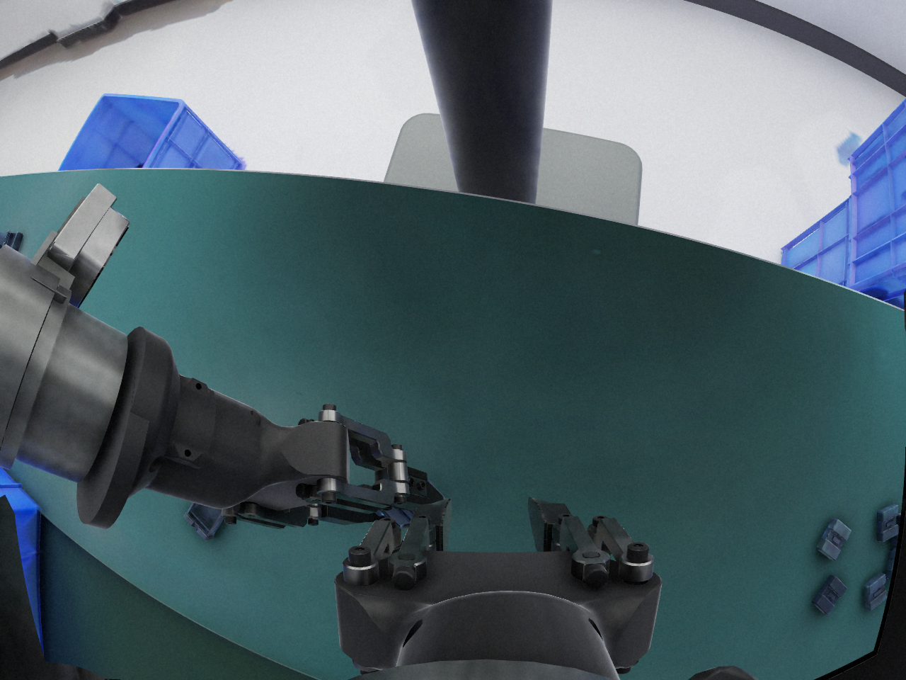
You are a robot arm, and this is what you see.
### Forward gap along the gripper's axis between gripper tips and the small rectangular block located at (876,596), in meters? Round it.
Along the tool axis, the small rectangular block located at (876,596) sits beyond the tool tip by 0.04 m.

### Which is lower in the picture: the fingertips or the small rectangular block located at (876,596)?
In the picture, the small rectangular block located at (876,596) appears lower than the fingertips.

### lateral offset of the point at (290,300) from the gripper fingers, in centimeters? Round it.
The TCP must translate sideways to align with the point at (290,300), by 16 cm left.

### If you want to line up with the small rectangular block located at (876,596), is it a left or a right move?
To reach the small rectangular block located at (876,596), the hand has to go right.

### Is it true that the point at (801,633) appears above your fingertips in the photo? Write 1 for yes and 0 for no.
0.

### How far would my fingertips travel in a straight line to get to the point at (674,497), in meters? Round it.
Distance from the claw tips to the point at (674,497) is estimated at 0.16 m.

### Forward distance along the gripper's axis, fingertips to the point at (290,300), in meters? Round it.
The forward offset of the point at (290,300) from the gripper's fingertips along the gripper's axis is 0.11 m.

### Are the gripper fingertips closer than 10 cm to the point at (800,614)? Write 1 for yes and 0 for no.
0

